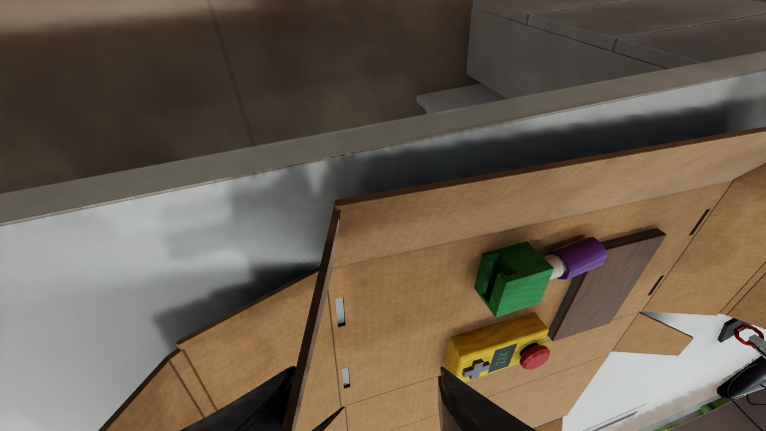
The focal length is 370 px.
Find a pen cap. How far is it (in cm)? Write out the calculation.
Pixel: (586, 248)
Endpoints: (572, 242), (584, 272)
Apparent size = √((584 - 572)² + (272 - 242)²) = 32 px
Physical size ≈ 1.9 cm
Depth = focal length · physical size / apparent size = 370 · 1.9 / 32 = 22.0 cm
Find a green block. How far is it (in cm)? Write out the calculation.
Pixel: (513, 289)
Endpoints: (474, 290), (563, 260)
Apparent size = √((563 - 474)² + (290 - 260)²) = 94 px
Physical size ≈ 5.5 cm
Depth = focal length · physical size / apparent size = 370 · 5.5 / 94 = 21.6 cm
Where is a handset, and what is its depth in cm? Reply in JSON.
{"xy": [500, 341], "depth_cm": 25.3}
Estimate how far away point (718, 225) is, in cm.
27.9
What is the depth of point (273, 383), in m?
0.115
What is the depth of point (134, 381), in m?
0.189
